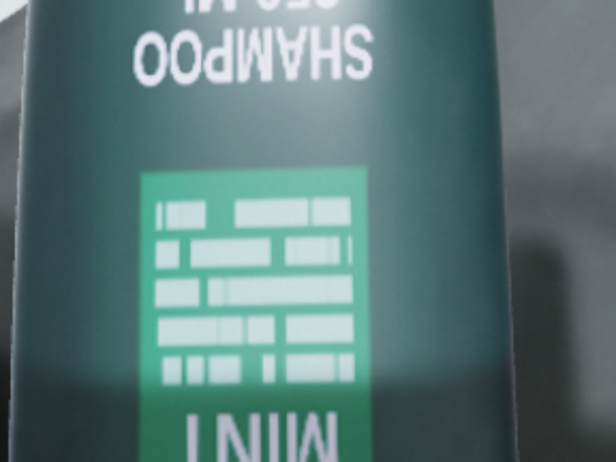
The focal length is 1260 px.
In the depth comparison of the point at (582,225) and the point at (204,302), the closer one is the point at (204,302).
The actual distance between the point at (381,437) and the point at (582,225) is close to 10.5cm.
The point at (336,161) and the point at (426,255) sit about 1.2cm from each other.
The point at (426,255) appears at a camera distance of 11.3cm.
